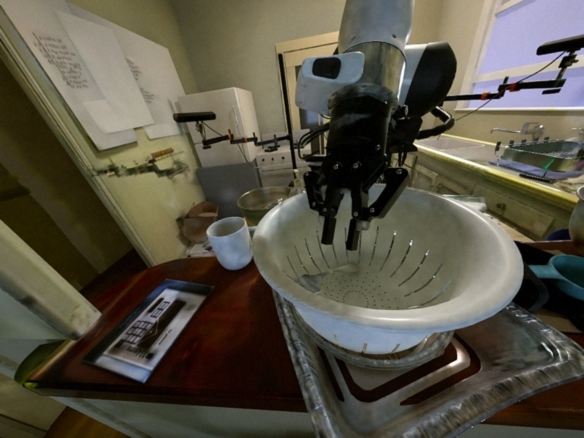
(1) Depth-wise, how much farther is the white mug at [220, 237] than the white colander at [442, 224], in inches?
Solution: 4.7 inches
(2) Depth reading at the dish rack at [542, 161], in inches?
Solution: 37.0 inches
(3) Compare the depth of the kitchen drawer at [533, 223] and the paper bag at [213, 215]. Which is farther?
Solution: the paper bag
(4) Can you estimate how far the booklet at [157, 318] is from the aluminium foil tray at [531, 351], in inches?
Solution: 20.1 inches
(5) What distance is the booklet at [157, 318] from the camera at, in inches?
Solution: 13.1 inches
(6) What is the distance between the camera and the aluminium foil tray at [531, 351], in inches?
Solution: 7.6 inches
